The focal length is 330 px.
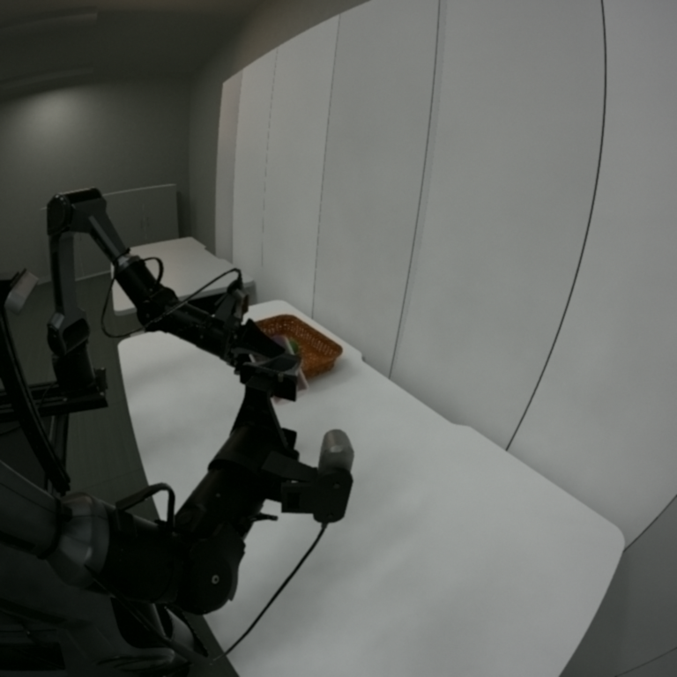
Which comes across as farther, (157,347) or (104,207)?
(157,347)

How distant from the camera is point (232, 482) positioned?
0.24 metres

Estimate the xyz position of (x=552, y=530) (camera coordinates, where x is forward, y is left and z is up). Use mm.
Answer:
(463, -399, -357)

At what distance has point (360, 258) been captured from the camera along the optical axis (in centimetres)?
92.5

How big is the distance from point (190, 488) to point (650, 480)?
33.98 inches

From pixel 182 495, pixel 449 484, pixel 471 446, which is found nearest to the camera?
pixel 182 495

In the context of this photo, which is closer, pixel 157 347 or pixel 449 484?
pixel 449 484

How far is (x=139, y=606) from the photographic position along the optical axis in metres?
0.18

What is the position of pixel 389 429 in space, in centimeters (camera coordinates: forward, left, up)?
(71.5, -11.2, -20.1)

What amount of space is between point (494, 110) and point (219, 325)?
0.65 metres

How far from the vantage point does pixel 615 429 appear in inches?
17.70

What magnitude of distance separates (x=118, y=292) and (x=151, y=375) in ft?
2.69

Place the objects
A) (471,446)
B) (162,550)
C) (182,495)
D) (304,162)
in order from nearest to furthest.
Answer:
1. (162,550)
2. (182,495)
3. (471,446)
4. (304,162)

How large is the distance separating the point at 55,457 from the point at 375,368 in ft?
2.73

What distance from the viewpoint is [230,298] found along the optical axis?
1.704ft

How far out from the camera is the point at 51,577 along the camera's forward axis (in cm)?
12.5

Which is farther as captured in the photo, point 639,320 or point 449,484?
point 449,484

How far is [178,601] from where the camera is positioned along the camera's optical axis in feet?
0.48

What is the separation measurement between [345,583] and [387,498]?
0.18 m

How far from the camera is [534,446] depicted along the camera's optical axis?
0.60 m

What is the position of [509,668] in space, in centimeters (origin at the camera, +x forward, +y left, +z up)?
(25.6, -23.8, -45.9)

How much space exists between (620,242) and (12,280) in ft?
2.89

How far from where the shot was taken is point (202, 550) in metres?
0.17
